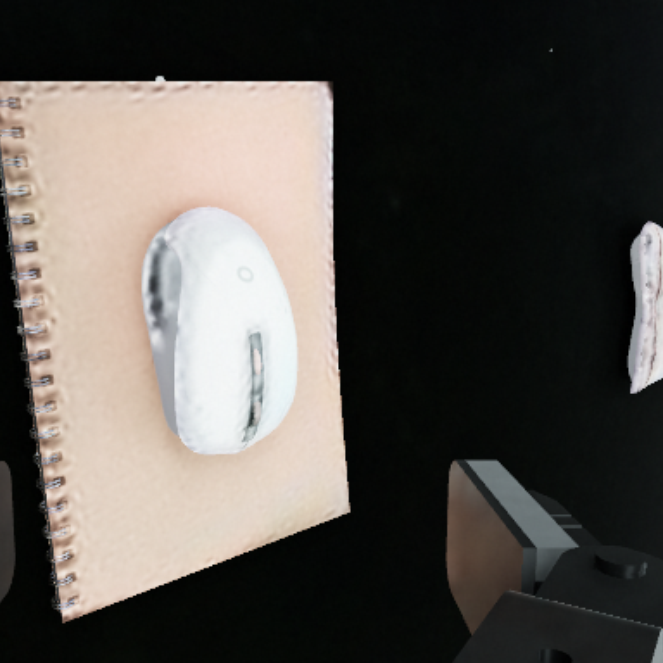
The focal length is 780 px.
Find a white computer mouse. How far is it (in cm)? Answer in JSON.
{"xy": [246, 377], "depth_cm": 30.1}
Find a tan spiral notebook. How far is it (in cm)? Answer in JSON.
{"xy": [147, 147], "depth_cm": 30.6}
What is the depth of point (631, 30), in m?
0.493
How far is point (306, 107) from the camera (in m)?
0.348
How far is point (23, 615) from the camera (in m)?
0.308
